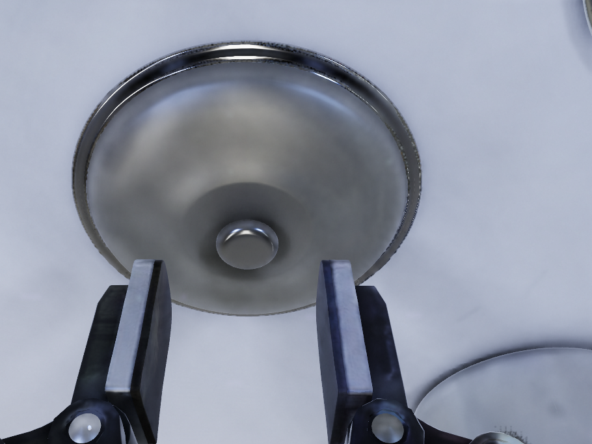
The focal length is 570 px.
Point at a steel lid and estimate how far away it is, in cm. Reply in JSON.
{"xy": [229, 224], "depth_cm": 14.5}
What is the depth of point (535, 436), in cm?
18.4
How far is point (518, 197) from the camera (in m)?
0.160
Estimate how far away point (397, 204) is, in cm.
15.3
